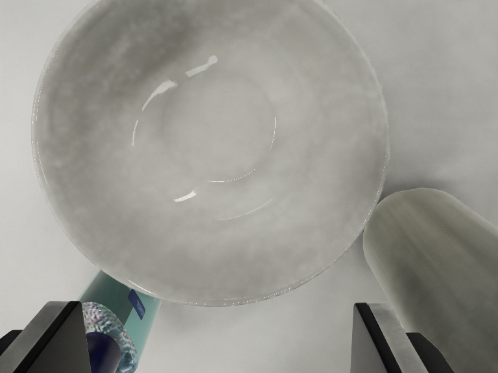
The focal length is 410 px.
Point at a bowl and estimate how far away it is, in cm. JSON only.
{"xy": [260, 159], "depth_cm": 25.1}
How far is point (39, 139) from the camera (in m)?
0.175
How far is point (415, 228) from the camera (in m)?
0.208
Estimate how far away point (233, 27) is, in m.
0.211
